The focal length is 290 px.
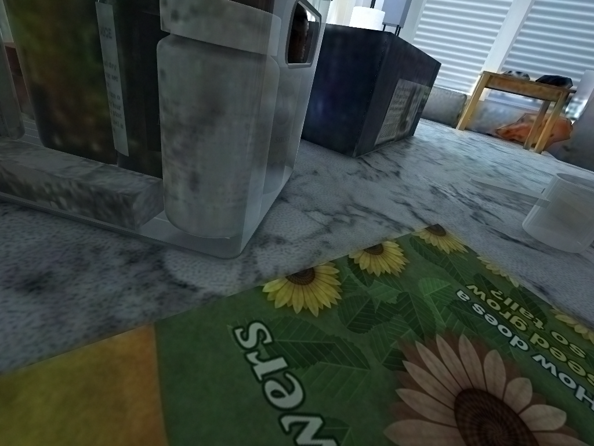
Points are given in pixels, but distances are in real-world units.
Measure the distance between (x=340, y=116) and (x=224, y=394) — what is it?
0.30 m

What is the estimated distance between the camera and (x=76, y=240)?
133 millimetres

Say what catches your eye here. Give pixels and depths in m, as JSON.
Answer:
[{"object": "translucent scoop", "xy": [567, 218], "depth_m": 0.212}]

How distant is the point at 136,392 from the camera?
0.214ft

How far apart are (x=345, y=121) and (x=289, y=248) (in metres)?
0.21

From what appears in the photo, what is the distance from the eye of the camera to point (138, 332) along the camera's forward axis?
7.5 centimetres

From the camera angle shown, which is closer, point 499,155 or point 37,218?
point 37,218

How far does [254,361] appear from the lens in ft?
0.26

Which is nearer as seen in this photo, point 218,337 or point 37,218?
point 218,337

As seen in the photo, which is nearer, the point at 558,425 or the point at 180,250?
the point at 558,425

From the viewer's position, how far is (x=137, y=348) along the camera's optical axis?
0.07m

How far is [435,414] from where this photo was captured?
0.08m

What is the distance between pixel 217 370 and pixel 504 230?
0.828 feet

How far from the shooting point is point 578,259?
0.22 meters

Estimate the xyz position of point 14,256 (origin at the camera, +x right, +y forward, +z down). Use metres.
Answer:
(-0.115, 0.118, 0.014)

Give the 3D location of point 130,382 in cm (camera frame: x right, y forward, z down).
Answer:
(-3.8, 6.6, 3.7)

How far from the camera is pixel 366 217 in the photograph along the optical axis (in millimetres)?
209
